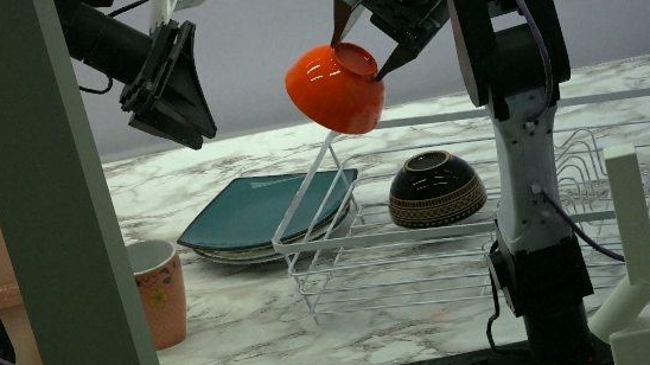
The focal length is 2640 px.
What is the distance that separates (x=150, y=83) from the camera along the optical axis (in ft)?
9.034

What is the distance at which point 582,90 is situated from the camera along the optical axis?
3.292m

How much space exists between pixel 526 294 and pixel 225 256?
497 mm

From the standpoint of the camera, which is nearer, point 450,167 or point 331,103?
point 331,103

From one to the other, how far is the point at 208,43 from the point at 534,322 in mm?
922

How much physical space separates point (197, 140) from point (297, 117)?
0.618 meters

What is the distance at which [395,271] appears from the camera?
2.946 meters

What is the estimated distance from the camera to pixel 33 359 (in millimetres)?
2901

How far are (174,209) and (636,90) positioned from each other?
62.5 centimetres

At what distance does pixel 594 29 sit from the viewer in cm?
335.8

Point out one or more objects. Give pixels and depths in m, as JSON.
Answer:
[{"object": "orange red bowl", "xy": [349, 68], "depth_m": 2.792}, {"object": "white wire dish rack", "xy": [488, 226], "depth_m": 2.730}, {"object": "black bowl", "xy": [452, 198], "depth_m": 2.944}]

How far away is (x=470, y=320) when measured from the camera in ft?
9.178

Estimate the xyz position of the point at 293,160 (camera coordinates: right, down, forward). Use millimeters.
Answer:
(-39, -27, 3303)

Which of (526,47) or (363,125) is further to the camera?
(363,125)

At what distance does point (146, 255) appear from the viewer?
9.600 feet

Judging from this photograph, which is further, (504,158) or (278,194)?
(278,194)

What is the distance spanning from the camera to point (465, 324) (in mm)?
2792

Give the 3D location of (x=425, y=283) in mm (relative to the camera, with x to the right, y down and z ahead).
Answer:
(110, 111, 2902)
